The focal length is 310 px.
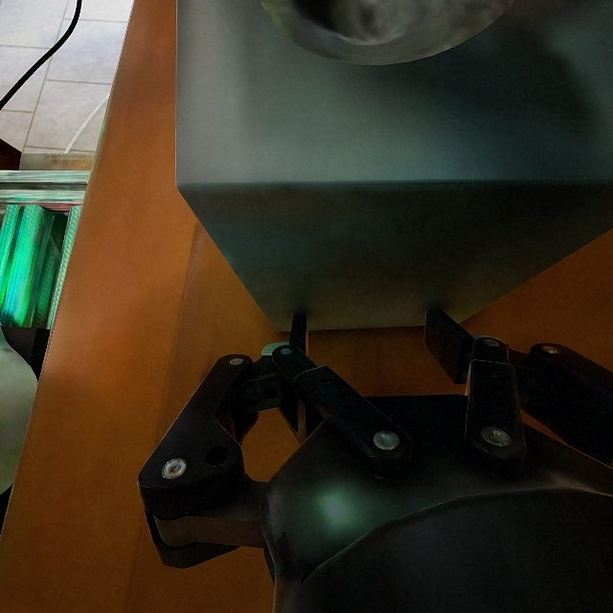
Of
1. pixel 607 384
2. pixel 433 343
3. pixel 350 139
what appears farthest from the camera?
pixel 433 343

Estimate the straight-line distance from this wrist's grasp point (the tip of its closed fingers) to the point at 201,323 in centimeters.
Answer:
10.4

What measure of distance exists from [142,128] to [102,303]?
0.431ft

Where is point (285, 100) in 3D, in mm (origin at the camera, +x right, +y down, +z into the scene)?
(-5, -46, 69)

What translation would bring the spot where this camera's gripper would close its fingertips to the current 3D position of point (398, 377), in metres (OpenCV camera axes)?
(0.024, 0.033, 0.018)

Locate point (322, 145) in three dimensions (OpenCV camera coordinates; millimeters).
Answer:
(3, -35, 68)

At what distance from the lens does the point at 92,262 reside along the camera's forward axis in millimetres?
210

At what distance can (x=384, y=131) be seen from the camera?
2.72 inches

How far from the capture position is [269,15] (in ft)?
0.244

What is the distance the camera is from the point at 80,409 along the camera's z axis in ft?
0.634

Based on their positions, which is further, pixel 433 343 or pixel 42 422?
pixel 42 422

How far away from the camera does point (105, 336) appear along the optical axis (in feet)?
0.659

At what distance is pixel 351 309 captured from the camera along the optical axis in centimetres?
15.4

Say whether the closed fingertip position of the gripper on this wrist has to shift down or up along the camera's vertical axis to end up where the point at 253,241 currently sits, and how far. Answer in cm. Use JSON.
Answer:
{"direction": "up", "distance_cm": 2.9}

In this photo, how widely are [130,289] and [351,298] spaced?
0.503 feet

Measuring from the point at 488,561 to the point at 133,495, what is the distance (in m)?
0.212

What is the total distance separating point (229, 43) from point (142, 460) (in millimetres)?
208

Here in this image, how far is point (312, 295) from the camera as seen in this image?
0.432ft

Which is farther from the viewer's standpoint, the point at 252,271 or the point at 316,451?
the point at 252,271

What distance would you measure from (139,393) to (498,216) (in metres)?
0.207

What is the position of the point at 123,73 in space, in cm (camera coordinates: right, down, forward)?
(-14.0, -17.9, 23.7)

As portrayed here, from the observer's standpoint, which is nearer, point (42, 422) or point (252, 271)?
point (252, 271)

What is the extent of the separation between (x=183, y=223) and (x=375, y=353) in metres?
0.156

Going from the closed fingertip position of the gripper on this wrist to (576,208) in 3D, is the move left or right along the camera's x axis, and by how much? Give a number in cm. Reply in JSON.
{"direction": "right", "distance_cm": 3.6}

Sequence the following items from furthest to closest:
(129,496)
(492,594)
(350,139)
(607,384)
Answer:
1. (129,496)
2. (607,384)
3. (350,139)
4. (492,594)

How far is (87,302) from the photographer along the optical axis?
0.674ft

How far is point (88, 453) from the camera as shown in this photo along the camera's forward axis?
188 millimetres
